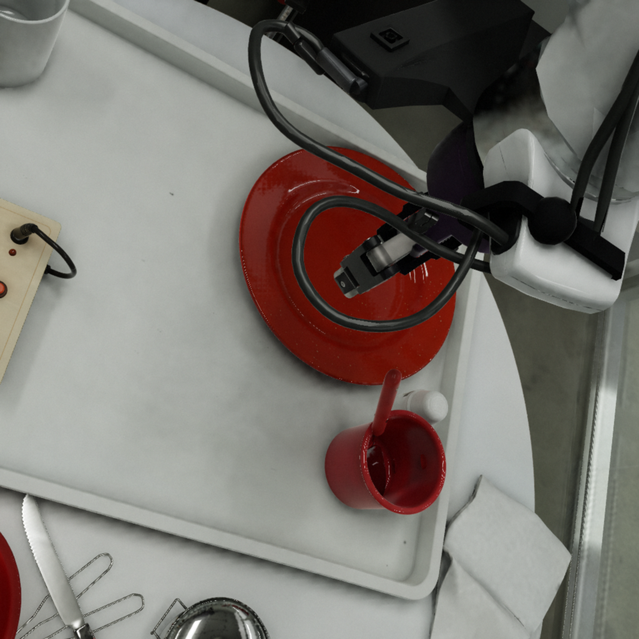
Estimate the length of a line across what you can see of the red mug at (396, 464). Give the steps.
Real size ≈ 11.1 cm
Edges: (332, 491), (443, 446)
Apparent size = √((443 - 332)² + (491 - 446)²) = 120 px
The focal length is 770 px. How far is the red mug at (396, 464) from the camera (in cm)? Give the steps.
Distance = focal length · real size / apparent size = 770 · 11.1 / 120 = 71.2 cm
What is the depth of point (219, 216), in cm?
74.4
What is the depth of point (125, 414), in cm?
64.9
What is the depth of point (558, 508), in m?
1.86
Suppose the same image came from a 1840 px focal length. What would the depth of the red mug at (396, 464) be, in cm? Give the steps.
Distance = focal length · real size / apparent size = 1840 · 11.1 / 120 = 170.2 cm
